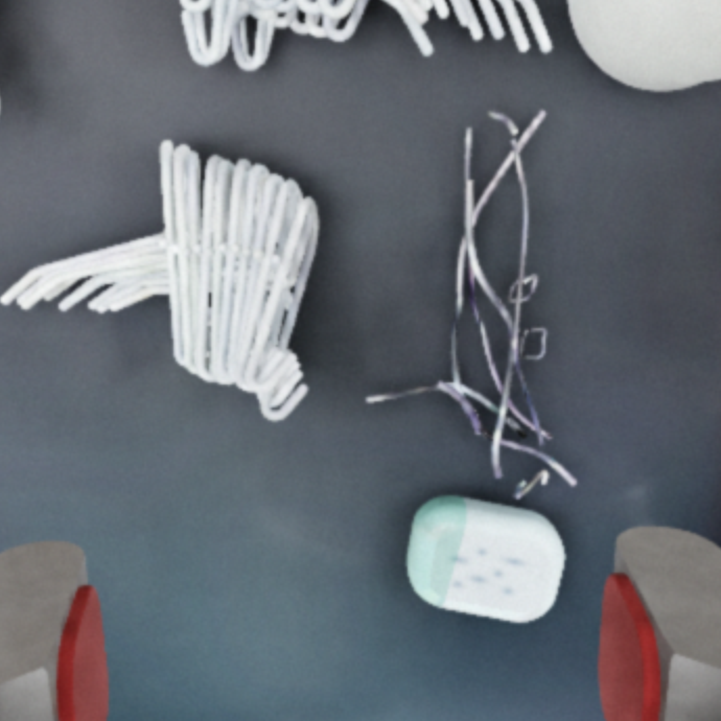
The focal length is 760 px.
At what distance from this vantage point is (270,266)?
0.244 meters

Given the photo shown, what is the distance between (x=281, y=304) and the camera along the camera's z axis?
0.878 ft

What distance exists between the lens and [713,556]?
0.147m

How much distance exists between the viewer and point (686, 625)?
0.409 ft

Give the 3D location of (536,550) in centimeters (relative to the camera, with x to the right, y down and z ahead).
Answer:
(6.7, 7.3, 29.5)

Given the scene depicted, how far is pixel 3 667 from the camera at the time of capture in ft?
0.373

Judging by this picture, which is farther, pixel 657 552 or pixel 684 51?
pixel 684 51

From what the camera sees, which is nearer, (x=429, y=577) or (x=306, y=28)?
(x=306, y=28)

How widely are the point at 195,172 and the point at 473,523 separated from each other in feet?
0.534

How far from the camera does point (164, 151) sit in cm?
24.2

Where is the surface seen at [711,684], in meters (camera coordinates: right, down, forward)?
(0.052, 0.048, 0.115)

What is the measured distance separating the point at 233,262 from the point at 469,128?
0.300ft

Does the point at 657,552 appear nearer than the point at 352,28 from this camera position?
Yes

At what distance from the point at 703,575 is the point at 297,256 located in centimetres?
16.5

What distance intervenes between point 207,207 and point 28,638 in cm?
15.7

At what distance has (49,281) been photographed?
0.255 m

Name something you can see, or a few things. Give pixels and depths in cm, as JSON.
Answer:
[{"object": "white earbud case", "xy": [448, 565], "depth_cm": 29.6}, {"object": "thin tangled strands", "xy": [458, 387], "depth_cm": 29.3}]

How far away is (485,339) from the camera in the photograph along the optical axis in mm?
289
